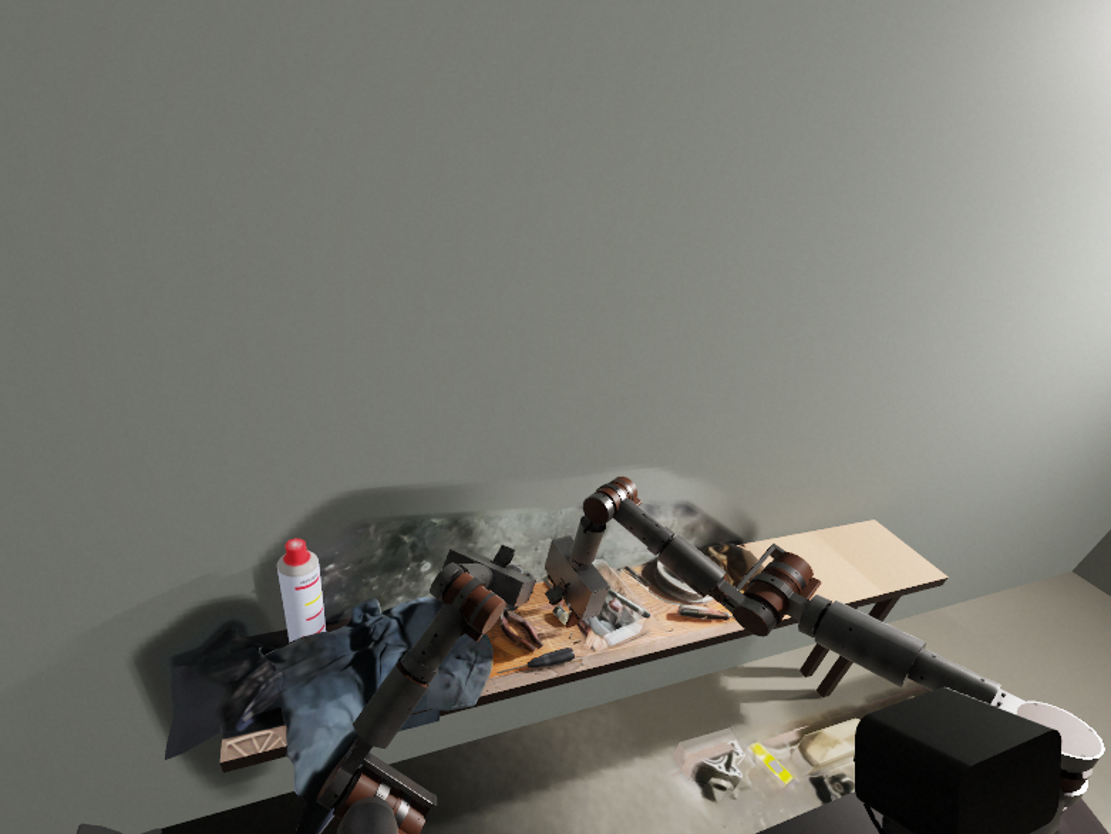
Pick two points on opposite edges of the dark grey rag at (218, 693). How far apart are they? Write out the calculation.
Real size ~ 19.5 cm
Opposite edges: (173, 712), (278, 670)
Size in the image = sqrt((278 - 173)**2 + (712 - 670)**2) = 113 px
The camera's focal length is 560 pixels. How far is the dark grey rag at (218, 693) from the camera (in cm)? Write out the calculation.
Depth = focal length * real size / size in the image = 560 * 19.5 / 113 = 96.6 cm
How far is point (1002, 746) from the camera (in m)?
0.36
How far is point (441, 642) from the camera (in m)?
0.78
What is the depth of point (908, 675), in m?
0.79
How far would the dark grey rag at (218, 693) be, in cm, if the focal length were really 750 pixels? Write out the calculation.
Depth = focal length * real size / size in the image = 750 * 19.5 / 113 = 129.4 cm
